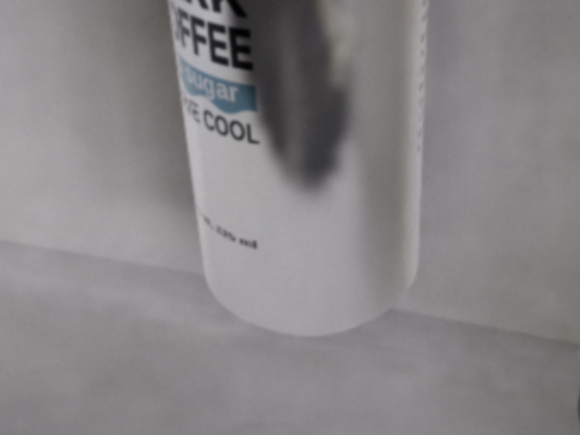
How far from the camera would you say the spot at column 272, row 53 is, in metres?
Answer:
0.179 metres from the camera.
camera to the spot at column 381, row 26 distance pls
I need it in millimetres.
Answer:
181 millimetres.
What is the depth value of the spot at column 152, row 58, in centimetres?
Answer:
Roughly 25.1 centimetres from the viewpoint.
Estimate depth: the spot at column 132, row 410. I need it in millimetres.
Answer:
It's 259 millimetres away.
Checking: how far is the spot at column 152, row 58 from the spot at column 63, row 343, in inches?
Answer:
Around 3.6 inches.
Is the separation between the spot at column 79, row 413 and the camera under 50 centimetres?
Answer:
yes
